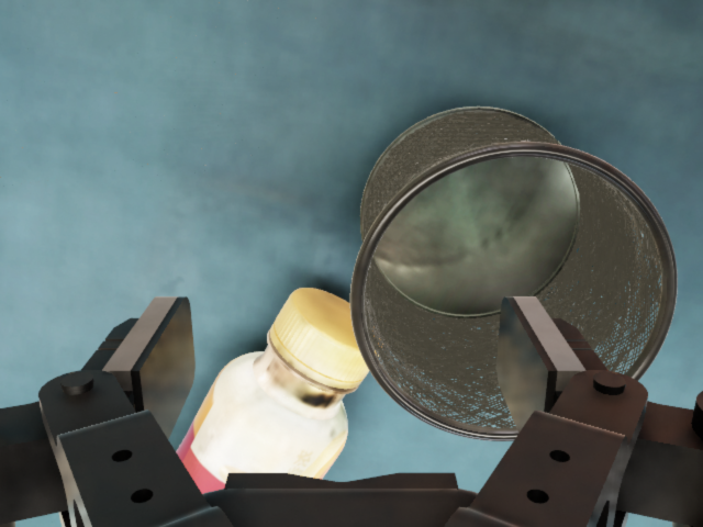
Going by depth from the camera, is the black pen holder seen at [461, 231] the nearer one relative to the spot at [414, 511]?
no

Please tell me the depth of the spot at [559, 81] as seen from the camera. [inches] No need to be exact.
~10 inches

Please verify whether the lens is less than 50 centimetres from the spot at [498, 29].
yes

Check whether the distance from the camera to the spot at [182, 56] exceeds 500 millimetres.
no

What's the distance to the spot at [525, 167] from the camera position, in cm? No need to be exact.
~26 centimetres

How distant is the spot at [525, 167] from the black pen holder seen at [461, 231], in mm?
~34 millimetres

